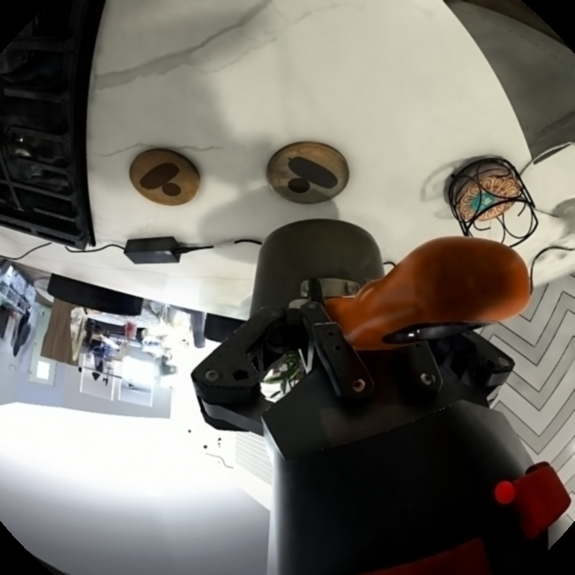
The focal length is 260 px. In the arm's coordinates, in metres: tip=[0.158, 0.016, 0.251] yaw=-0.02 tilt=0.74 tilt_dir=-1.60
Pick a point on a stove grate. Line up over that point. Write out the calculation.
Stove grate: at (46, 163)
Where the gripper would land: (324, 136)
Offset right in the picture ~ -0.353 m
Offset up in the picture ~ 0.041 m (as if seen from straight overhead; perspective puts the point's pixel below the landing spot)
Picture right, in the arm's axes = (cos(yaw), sin(yaw)) = (cos(-0.02), sin(-0.02)) = (1.000, -0.020)
Picture up, in the arm's axes = (-sin(yaw), cos(yaw)) = (0.020, 1.000)
Move = offset right * picture right + offset up * picture up = -0.353 * (1.000, -0.020) + 0.041 * (0.020, 1.000) = (-0.352, 0.048) m
New position = tip + move = (0.158, 0.016) + (-0.352, 0.048) = (-0.194, 0.064) m
Length of the move = sqrt((-0.352)**2 + 0.048**2) = 0.355 m
Lined up to begin with (within 0.02 m)? 0.355 >= 0.02, so no
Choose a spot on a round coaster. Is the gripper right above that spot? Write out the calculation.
Round coaster: at (310, 181)
Where the gripper would land: (324, 136)
Offset right in the picture ~ -0.011 m
Offset up in the picture ~ -0.062 m
Picture right, in the arm's axes = (cos(yaw), sin(yaw)) = (cos(-0.02), sin(-0.02)) = (1.000, -0.020)
Picture up, in the arm's axes = (-sin(yaw), cos(yaw)) = (0.020, 1.000)
Move = offset right * picture right + offset up * picture up = -0.011 * (1.000, -0.020) + (-0.062) * (0.020, 1.000) = (-0.012, -0.062) m
New position = tip + move = (0.158, 0.016) + (-0.012, -0.062) = (0.146, -0.046) m
Length of the move = sqrt((-0.012)**2 + (-0.062)**2) = 0.063 m
Lined up (within 0.02 m)? 0.063 >= 0.02, so no
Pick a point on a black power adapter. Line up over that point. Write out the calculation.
Black power adapter: at (141, 256)
Where the gripper would land: (324, 136)
Offset right in the picture ~ -0.316 m
Offset up in the picture ~ -0.212 m
Picture right, in the arm's axes = (cos(yaw), sin(yaw)) = (cos(-0.02), sin(-0.02)) = (1.000, -0.020)
Picture up, in the arm's axes = (-sin(yaw), cos(yaw)) = (0.020, 1.000)
Move = offset right * picture right + offset up * picture up = -0.316 * (1.000, -0.020) + (-0.212) * (0.020, 1.000) = (-0.320, -0.206) m
New position = tip + move = (0.158, 0.016) + (-0.320, -0.206) = (-0.162, -0.190) m
Length of the move = sqrt((-0.320)**2 + (-0.206)**2) = 0.381 m
Lined up to begin with (within 0.02 m)? 0.381 >= 0.02, so no
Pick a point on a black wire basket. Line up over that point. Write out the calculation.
Black wire basket: at (510, 199)
Where the gripper would land: (324, 136)
Offset right in the picture ~ 0.201 m
Offset up in the picture ~ 0.025 m (as if seen from straight overhead; perspective puts the point's pixel below the landing spot)
Picture right, in the arm's axes = (cos(yaw), sin(yaw)) = (cos(-0.02), sin(-0.02)) = (1.000, -0.020)
Picture up, in the arm's axes = (-sin(yaw), cos(yaw)) = (0.020, 1.000)
Move = offset right * picture right + offset up * picture up = 0.201 * (1.000, -0.020) + 0.025 * (0.020, 1.000) = (0.202, 0.021) m
New position = tip + move = (0.158, 0.016) + (0.202, 0.021) = (0.360, 0.037) m
Length of the move = sqrt(0.202**2 + 0.021**2) = 0.203 m
Lined up to begin with (within 0.02 m)? 0.203 >= 0.02, so no
